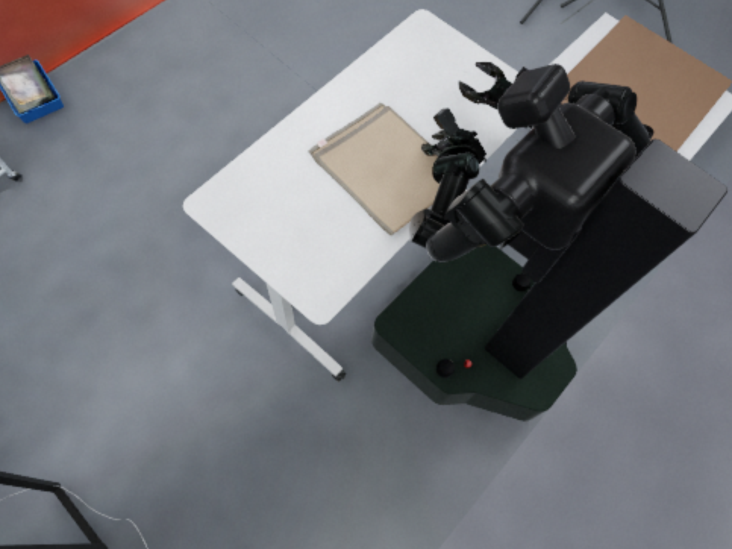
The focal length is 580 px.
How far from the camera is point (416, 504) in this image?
222.7 cm

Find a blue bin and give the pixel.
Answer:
[46,108]

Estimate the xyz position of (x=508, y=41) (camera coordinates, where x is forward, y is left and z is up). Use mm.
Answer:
(3239, -793, 1292)

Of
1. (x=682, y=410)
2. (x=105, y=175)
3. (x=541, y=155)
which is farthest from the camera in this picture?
(x=105, y=175)

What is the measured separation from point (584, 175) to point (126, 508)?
1.979 metres

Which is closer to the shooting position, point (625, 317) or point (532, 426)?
point (532, 426)

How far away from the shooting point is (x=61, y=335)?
2.450m

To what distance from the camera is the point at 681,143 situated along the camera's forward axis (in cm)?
286.6

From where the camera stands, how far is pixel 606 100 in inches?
53.17

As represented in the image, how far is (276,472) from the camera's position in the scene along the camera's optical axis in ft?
7.407

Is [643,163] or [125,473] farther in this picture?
[125,473]

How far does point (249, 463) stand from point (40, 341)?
3.311 ft

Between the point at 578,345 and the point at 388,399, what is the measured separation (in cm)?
86.7

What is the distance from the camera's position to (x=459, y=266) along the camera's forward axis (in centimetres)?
229.7

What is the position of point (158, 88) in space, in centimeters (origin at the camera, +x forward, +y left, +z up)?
(300.0, 104.9, 93.9)

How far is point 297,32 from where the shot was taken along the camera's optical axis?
3.198m

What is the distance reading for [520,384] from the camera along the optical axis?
211.3cm

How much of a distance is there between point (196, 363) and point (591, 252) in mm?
1684
